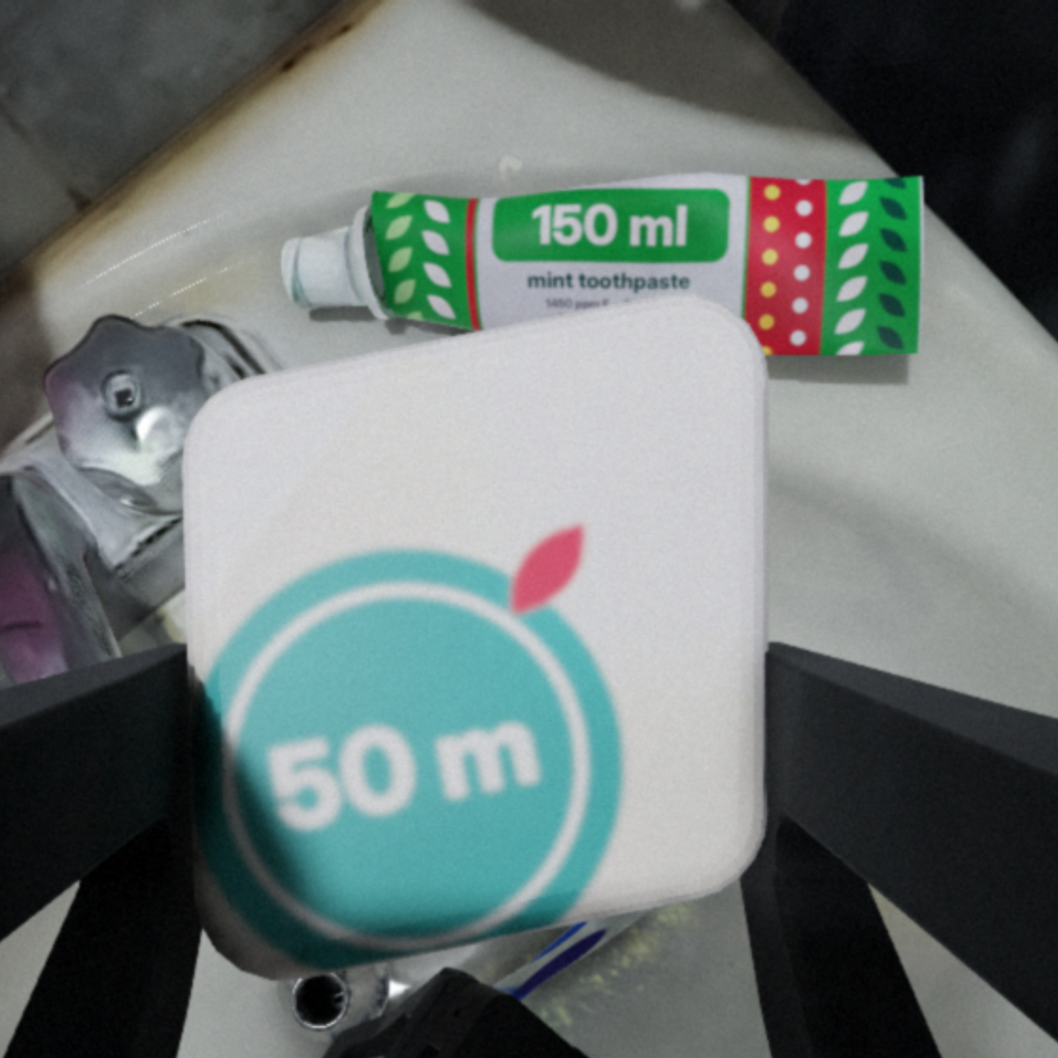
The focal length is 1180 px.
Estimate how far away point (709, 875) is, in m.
0.078
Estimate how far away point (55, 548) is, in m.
0.283
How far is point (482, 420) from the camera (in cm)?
8.0
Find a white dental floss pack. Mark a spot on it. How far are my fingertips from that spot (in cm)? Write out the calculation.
Where the fingertips would meet: pixel (476, 719), depth ≈ 9.1 cm
White dental floss pack: pixel (475, 526), depth ≈ 8.0 cm
Ahead = object depth - fingertip depth = 8.0 - 9.1 = -1.1 cm
Right of the fingertips ≈ 0.0 cm
Down from the fingertips ≈ -1.4 cm
Straight-line distance = √(ahead² + right² + down²) = √((-1.1)² + 0.0² + (-1.4)²) = 1.8 cm
